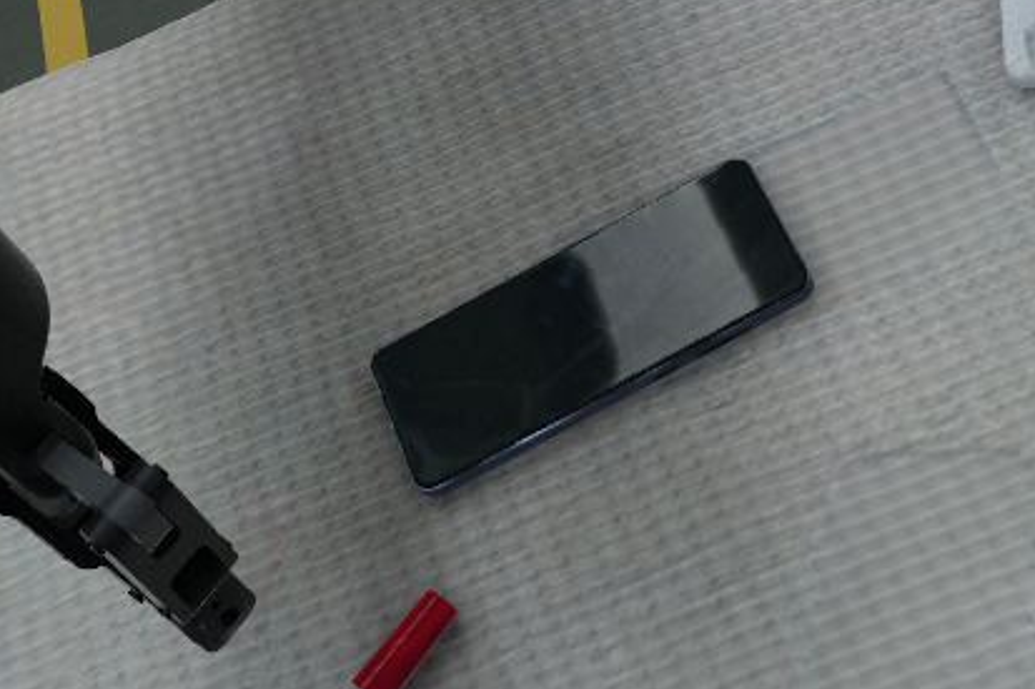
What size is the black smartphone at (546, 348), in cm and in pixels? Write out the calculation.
Physical size: about 16.5 cm
Edges: (393, 431), (781, 222)
Size in the image = sqrt((781 - 393)^2 + (431 - 222)^2) = 441 px
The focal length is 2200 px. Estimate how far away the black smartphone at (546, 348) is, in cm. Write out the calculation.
Depth = focal length * physical size / size in the image = 2200 * 16.5 / 441 = 82.3 cm
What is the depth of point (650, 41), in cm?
89.0
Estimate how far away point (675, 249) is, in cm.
82.4
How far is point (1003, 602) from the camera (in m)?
0.721
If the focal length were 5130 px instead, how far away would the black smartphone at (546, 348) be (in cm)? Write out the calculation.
Depth = focal length * physical size / size in the image = 5130 * 16.5 / 441 = 191.9 cm
